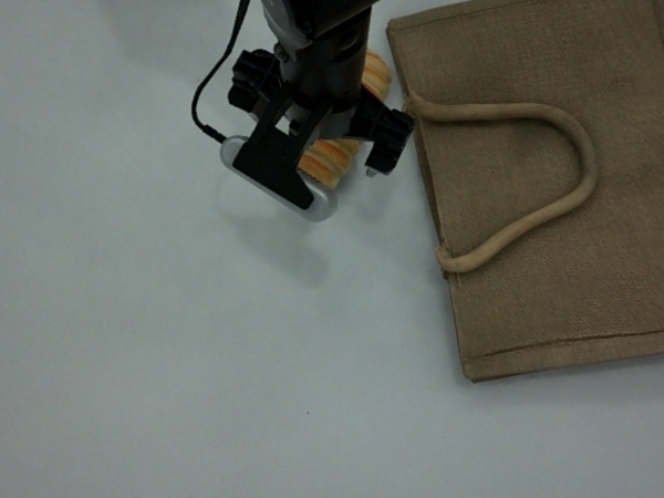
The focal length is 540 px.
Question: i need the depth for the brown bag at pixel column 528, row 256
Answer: 46.7 centimeters

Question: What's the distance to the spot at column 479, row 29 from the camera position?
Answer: 53.3 centimeters

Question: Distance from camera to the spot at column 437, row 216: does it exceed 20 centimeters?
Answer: yes

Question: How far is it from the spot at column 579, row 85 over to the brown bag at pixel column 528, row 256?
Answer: 17.9 centimeters

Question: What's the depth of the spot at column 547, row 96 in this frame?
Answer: 50.8 centimeters

